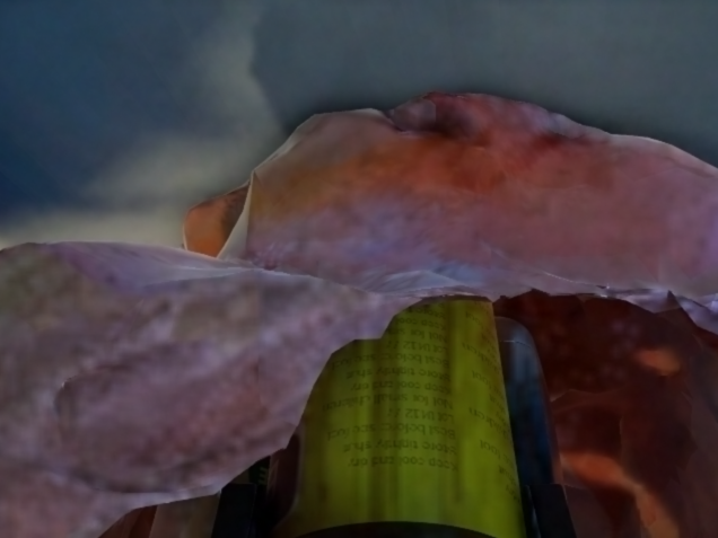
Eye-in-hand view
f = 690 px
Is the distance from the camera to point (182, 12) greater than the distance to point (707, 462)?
no

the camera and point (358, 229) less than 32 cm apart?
yes

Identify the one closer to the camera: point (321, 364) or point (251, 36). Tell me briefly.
Point (321, 364) sits closer.

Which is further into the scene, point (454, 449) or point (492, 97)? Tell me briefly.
Point (492, 97).

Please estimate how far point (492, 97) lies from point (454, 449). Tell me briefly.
Just about 8.0 cm.

